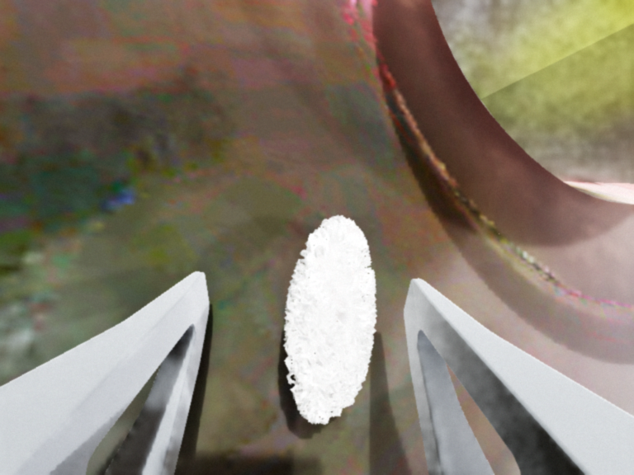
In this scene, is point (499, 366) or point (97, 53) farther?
point (97, 53)

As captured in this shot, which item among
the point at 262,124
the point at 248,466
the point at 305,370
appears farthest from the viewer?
the point at 262,124

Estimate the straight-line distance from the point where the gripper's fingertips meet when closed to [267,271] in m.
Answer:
0.03

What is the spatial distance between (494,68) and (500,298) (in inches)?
3.89

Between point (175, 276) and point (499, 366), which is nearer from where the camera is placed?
point (499, 366)

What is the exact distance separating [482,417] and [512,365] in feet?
0.38

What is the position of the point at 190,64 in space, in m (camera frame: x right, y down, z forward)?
(-0.045, -0.062, 0.141)

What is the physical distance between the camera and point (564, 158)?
0.538 ft

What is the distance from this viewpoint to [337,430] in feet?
0.46

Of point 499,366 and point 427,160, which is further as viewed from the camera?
point 427,160

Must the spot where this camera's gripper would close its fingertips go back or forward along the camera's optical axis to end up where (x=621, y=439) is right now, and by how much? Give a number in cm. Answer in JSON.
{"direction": "back", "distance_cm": 6.4}

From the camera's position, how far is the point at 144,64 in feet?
0.44

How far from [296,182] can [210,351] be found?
68 mm

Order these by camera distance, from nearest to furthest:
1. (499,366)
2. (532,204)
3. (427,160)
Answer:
(499,366) → (427,160) → (532,204)

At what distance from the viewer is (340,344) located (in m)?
0.10

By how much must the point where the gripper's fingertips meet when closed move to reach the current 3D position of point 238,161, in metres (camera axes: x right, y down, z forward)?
(-0.026, -0.044, 0.026)

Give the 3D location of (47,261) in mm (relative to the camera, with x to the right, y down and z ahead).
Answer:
(-78, 7, 114)

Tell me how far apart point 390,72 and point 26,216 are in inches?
5.91

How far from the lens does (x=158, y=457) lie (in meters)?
0.09

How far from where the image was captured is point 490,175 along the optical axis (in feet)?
0.63

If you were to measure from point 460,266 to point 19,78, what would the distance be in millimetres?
174

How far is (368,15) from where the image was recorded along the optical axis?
0.582ft

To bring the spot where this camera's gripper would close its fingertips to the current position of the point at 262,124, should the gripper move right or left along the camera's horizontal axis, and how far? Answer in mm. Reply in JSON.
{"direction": "left", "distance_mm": 18}

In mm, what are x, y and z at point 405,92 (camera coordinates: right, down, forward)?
(40, -66, 179)

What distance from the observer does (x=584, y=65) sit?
0.12 m

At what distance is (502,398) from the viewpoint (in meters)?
0.06

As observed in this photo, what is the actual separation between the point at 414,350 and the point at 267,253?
61mm
